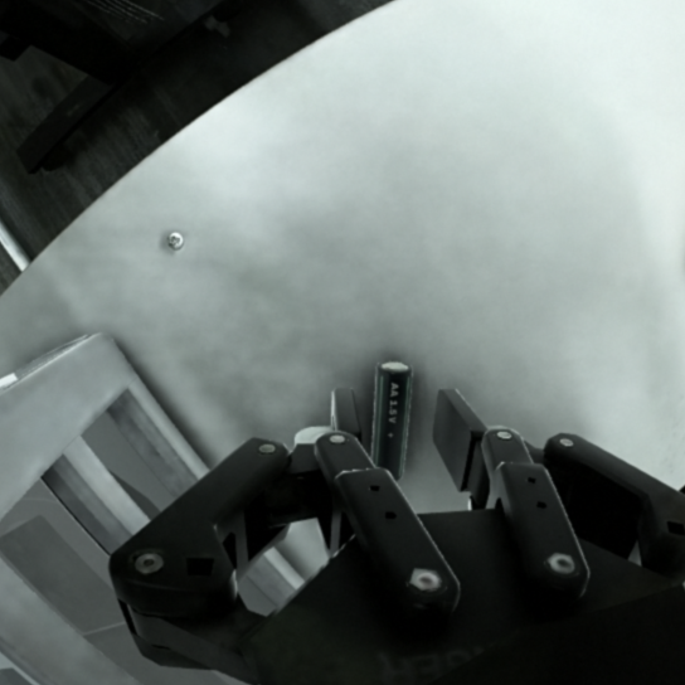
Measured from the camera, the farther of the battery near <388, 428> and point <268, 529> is the battery near <388, 428>.
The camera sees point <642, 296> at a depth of 0.18 m.
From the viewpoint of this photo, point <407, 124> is 0.16 m away.
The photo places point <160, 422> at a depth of 0.17 m.
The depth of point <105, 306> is 0.17 m.
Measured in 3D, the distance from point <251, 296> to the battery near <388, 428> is 0.07 m.
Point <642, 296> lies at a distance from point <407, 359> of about 0.12 m.
